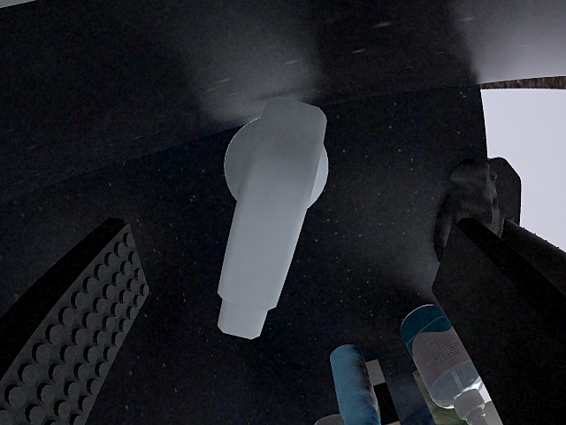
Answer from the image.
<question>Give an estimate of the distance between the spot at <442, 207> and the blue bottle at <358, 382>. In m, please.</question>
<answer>Approximately 0.218 meters.</answer>
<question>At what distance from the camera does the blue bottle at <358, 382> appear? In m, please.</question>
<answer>Approximately 0.267 meters.</answer>
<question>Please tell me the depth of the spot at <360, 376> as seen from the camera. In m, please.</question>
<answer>Approximately 0.275 meters.</answer>
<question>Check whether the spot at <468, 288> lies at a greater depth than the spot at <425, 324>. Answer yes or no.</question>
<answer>No.</answer>
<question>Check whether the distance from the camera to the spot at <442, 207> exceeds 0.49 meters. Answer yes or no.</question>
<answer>No.</answer>
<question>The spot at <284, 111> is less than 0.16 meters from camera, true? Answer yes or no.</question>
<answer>Yes.</answer>
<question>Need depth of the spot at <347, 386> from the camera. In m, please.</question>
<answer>Approximately 0.267 meters.</answer>
